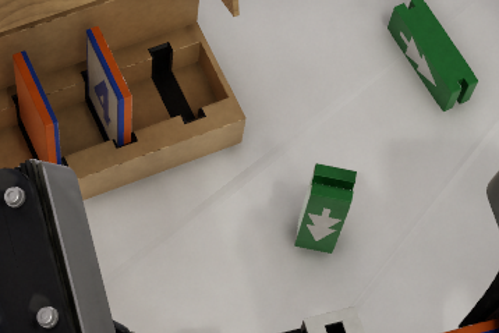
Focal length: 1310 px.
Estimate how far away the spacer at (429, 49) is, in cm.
82.9
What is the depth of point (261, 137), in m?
0.814
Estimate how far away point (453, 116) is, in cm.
83.0
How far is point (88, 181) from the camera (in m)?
0.770
